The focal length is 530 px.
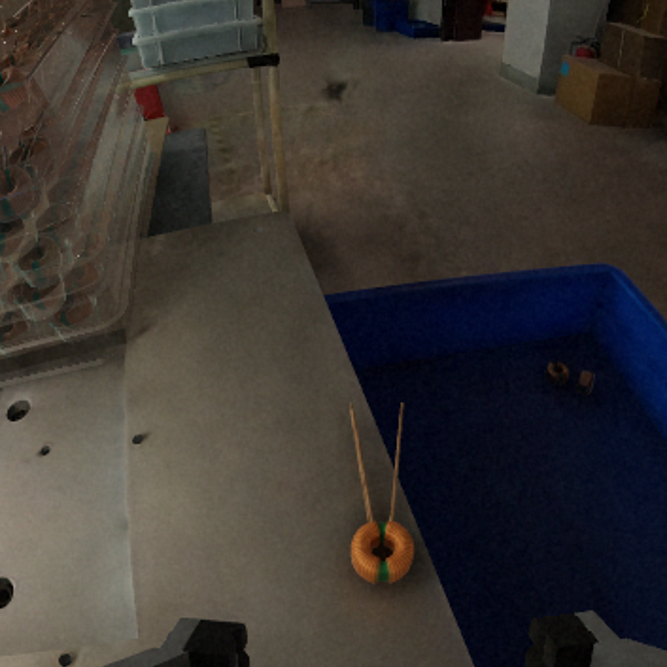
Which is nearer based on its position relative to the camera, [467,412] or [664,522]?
[664,522]

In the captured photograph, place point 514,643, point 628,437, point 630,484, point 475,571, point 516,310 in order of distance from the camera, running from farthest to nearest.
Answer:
point 516,310 > point 628,437 > point 630,484 > point 475,571 > point 514,643

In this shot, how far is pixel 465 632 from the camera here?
288 mm

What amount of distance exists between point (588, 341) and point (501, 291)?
0.12 meters

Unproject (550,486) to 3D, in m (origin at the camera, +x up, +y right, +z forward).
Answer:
(-0.113, 0.164, 0.365)

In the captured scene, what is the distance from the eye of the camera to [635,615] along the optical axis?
0.28 meters

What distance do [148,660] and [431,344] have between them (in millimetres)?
405

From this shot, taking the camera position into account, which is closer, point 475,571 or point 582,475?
point 475,571

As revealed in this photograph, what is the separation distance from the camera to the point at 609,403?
0.42m

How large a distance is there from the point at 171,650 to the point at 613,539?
348 millimetres

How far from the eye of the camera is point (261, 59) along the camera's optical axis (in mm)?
1146

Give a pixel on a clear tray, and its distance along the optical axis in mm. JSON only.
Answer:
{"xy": [0, 38], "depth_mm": 155}

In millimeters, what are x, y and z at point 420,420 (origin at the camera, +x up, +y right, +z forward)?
(-69, 70, 419)

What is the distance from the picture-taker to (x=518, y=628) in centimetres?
28.6

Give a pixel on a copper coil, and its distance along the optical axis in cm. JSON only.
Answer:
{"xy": [392, 535], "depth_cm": 16.3}

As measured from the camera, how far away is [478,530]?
34.3 cm

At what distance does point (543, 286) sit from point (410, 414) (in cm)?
16.7

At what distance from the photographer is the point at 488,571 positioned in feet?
1.04

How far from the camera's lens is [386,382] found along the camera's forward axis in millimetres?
452
